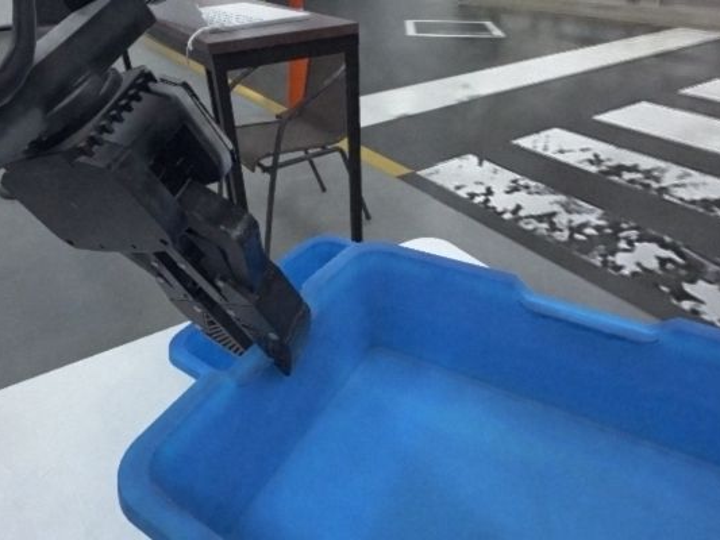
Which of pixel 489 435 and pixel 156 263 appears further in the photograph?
pixel 489 435

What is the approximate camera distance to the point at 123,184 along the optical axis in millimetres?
176

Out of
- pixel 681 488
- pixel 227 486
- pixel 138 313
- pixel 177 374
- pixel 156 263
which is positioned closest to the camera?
pixel 156 263

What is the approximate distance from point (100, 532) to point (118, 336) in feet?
4.847

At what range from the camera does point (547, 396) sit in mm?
346

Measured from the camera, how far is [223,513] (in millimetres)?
267

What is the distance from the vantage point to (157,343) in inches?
22.15

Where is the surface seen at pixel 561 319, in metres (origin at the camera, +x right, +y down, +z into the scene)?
(0.122, 0.030, 0.322)

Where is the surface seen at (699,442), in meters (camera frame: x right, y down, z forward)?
(0.196, 0.100, 0.311)

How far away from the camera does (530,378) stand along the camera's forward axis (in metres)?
0.348

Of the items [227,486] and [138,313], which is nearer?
[227,486]

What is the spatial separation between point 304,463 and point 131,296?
180.5 centimetres

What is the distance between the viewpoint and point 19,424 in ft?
1.545

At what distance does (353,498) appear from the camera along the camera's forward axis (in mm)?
291

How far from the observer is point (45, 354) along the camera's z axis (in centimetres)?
165.9

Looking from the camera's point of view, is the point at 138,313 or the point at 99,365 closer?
the point at 99,365

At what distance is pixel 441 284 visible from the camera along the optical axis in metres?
0.357

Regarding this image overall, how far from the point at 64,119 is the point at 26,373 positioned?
68.39 inches

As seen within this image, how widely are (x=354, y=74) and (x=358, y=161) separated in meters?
0.205

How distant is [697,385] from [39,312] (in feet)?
6.722

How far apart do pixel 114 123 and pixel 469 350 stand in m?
0.264

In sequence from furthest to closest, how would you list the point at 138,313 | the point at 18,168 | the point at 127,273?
the point at 127,273 → the point at 138,313 → the point at 18,168

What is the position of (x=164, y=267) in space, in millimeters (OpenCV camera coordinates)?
(-94, -1, 247)
